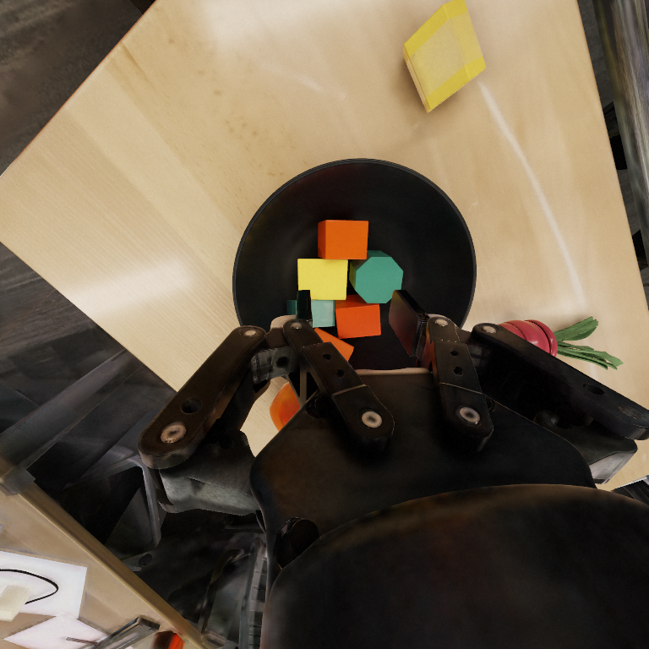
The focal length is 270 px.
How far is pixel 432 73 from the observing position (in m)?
0.174

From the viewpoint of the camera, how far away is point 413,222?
0.214m

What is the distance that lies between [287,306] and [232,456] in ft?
0.583

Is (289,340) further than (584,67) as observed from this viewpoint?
No

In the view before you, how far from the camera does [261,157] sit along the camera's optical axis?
0.213 metres

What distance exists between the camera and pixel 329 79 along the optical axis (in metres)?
0.196

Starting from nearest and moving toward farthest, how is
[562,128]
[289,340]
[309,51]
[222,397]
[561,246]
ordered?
[222,397]
[289,340]
[309,51]
[562,128]
[561,246]

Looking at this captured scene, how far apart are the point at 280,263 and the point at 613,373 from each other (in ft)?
1.277

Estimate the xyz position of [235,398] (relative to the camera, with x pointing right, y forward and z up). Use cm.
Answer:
(-2.9, 8.8, -2.4)

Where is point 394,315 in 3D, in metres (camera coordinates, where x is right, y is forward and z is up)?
(0.040, 0.157, 0.005)

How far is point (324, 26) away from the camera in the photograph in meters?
0.185

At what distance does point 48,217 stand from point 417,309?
296 millimetres

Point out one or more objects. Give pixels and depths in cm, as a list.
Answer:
- yellow block (441, 64): 17.0 cm
- orange-red block (352, 312): 22.3 cm
- red-orange block (340, 231): 19.9 cm
- green octagonal block (382, 283): 21.5 cm
- radish (586, 352): 26.5 cm

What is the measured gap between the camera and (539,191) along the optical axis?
0.232 metres

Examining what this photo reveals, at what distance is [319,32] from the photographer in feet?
0.611

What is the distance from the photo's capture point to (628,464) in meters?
0.373

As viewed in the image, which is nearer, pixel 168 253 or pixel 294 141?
pixel 294 141

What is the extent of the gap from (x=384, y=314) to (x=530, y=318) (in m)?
0.153
